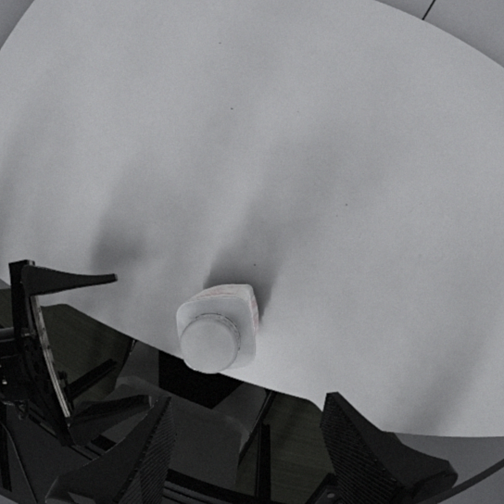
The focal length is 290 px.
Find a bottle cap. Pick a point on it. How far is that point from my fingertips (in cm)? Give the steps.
Where the fingertips would meet: pixel (249, 412), depth ≈ 11.7 cm
Bottle cap: pixel (200, 339), depth ≈ 17.9 cm
Forward = object depth - fingertip depth = 17.9 - 11.7 = 6.2 cm
Right of the fingertips ≈ -2.9 cm
Down from the fingertips ≈ -1.4 cm
Total distance = √(forward² + right² + down²) = √(6.2² + (-2.9)² + (-1.4)²) = 7.0 cm
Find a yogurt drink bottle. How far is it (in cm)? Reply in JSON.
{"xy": [227, 307], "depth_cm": 20.2}
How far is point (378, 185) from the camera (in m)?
0.295
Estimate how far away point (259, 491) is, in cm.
45.3
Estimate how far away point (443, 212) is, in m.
0.285
